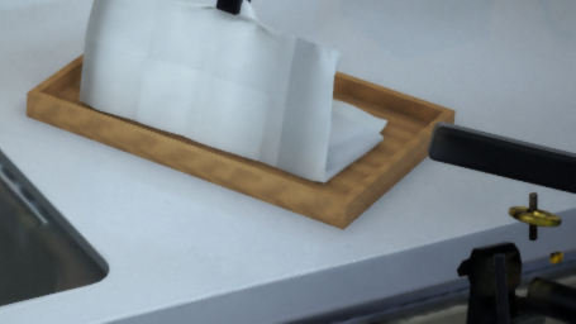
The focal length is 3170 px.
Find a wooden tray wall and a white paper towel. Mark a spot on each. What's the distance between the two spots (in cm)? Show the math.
Wooden tray wall: pixel (306, 196), depth ~ 275.7 cm
White paper towel: pixel (231, 71), depth ~ 282.4 cm
Offset across the image ~ 12.7 cm
Depth offset = 282.4 - 275.7 = 6.7 cm
Distance = sqrt(offset across the image**2 + depth offset**2) = sqrt(12.7**2 + 6.7**2) = 14.4 cm
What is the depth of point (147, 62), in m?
2.857
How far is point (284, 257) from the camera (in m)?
2.704
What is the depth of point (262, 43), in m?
2.806
